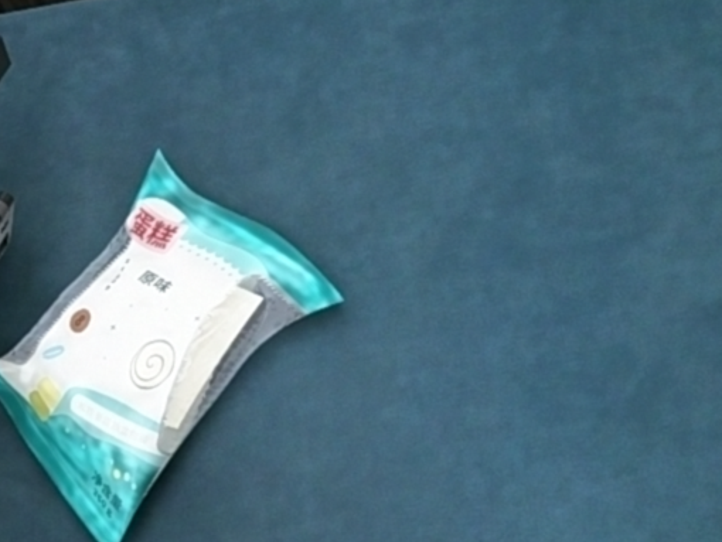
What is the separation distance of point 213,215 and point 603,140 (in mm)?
278

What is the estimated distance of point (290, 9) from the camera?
1285mm

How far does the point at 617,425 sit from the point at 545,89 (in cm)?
25.7

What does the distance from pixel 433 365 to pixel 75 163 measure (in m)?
0.32

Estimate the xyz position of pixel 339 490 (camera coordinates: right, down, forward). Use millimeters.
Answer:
(-14, 142, 1115)

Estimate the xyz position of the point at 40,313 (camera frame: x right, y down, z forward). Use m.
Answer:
(-0.227, 0.030, 1.210)

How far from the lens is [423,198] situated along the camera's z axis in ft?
3.92

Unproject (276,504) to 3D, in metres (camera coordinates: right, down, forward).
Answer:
(-0.055, 0.152, 1.118)

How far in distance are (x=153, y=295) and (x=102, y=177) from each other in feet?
0.47

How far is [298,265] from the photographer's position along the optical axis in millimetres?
1171

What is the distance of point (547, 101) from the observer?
1.21 m

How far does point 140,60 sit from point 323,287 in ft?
0.85

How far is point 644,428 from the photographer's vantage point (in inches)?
43.19

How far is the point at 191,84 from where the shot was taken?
1271 millimetres

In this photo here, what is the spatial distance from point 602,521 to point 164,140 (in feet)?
1.40

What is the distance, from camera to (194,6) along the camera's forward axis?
1302mm

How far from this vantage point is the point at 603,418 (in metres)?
1.10

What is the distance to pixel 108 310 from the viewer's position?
3.754ft
